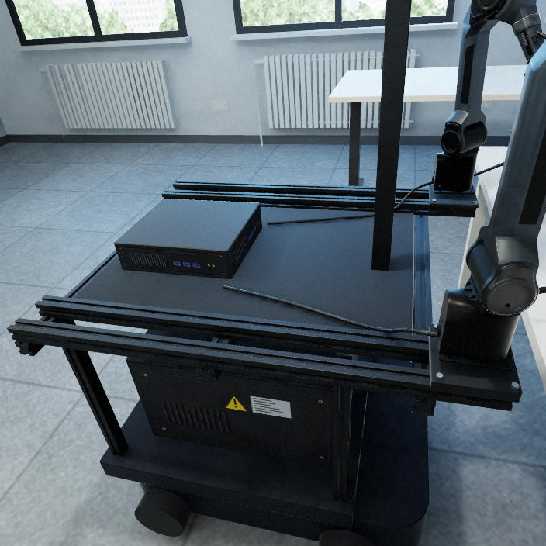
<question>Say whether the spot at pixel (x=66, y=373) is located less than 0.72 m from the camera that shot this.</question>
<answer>Nope.</answer>
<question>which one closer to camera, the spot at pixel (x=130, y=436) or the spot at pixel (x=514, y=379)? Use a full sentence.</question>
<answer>Between the spot at pixel (x=130, y=436) and the spot at pixel (x=514, y=379), the lens is nearest to the spot at pixel (x=514, y=379).</answer>
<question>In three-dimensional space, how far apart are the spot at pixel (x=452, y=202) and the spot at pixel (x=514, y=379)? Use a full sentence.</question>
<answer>distance from the spot at pixel (x=452, y=202) to the spot at pixel (x=514, y=379) is roughly 0.585 m</answer>
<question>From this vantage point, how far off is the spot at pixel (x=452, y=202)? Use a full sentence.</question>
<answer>The distance from the camera to the spot at pixel (x=452, y=202) is 1.056 m.</answer>
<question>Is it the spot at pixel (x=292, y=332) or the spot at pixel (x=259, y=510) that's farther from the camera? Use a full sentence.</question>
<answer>Out of the spot at pixel (x=292, y=332) and the spot at pixel (x=259, y=510), the one further from the camera is the spot at pixel (x=259, y=510).</answer>
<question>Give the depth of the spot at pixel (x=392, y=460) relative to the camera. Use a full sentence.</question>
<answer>The spot at pixel (x=392, y=460) is at a depth of 1.105 m.</answer>
